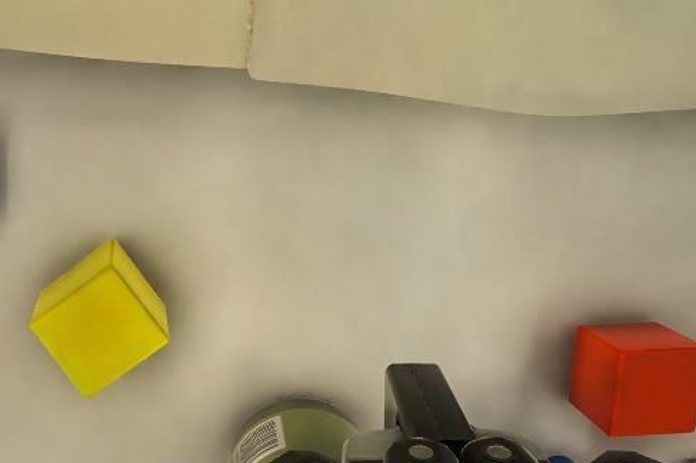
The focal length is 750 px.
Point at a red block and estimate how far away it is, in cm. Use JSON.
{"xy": [618, 360], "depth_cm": 23.6}
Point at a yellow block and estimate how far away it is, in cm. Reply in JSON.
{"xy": [79, 325], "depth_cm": 21.9}
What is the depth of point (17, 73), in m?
0.23
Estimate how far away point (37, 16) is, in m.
0.19
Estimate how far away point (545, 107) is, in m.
0.20
